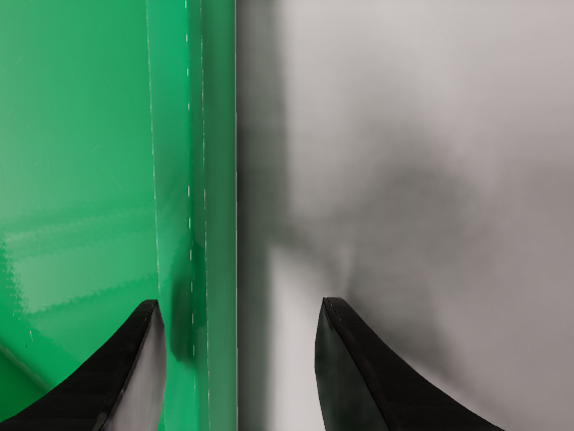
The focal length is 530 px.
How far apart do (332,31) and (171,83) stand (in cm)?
3.8

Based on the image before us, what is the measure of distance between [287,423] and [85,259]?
0.361ft

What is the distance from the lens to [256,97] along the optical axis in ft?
0.453

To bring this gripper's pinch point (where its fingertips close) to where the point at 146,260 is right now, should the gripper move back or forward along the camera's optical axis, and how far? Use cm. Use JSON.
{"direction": "forward", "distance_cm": 6.0}

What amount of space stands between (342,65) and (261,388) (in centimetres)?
9.5

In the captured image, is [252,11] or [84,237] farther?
[84,237]

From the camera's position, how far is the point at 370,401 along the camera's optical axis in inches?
3.10

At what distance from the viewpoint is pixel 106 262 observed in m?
0.201

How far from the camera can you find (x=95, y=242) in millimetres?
204

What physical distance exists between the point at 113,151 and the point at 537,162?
13.8cm

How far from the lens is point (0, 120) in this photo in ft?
0.802

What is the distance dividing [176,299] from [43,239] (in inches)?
5.70

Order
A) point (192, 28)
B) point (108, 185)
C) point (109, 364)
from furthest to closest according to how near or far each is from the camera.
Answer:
point (108, 185) → point (192, 28) → point (109, 364)

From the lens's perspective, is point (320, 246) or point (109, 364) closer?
point (109, 364)

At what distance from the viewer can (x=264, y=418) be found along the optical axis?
15.9 cm

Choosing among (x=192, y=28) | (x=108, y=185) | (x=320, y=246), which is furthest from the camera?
(x=108, y=185)

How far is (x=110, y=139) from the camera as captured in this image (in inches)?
7.23

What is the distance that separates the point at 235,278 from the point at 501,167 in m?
0.080

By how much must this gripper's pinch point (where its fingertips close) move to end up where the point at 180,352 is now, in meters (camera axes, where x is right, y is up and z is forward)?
(-0.013, -0.007, 0.001)

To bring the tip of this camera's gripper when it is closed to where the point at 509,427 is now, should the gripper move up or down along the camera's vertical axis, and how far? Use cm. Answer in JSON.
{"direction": "down", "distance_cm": 1.8}

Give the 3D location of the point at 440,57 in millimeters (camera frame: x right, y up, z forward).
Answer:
(30, 31, 104)

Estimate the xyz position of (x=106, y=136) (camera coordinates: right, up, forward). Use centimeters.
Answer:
(-6.4, 2.8, 18.5)

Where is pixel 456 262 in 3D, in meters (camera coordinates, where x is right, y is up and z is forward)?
(0.035, -0.010, 0.110)

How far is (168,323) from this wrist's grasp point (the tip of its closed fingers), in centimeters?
1.7

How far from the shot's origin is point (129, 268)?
191 millimetres

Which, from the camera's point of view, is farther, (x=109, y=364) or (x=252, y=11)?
(x=252, y=11)

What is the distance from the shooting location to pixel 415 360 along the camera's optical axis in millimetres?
121
